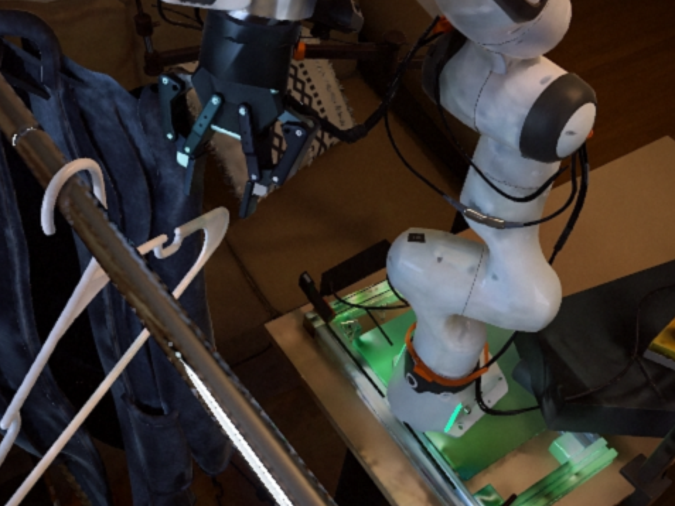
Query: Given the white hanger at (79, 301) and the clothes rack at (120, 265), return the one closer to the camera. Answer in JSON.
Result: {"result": "clothes rack"}
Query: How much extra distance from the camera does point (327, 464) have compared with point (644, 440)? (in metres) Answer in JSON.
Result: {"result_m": 0.68}
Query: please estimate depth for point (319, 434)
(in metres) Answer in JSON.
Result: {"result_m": 2.25}
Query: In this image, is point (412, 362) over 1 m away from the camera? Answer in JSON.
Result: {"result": true}
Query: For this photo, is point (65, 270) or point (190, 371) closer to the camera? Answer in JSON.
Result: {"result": "point (190, 371)"}
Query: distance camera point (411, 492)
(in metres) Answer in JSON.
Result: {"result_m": 1.38}
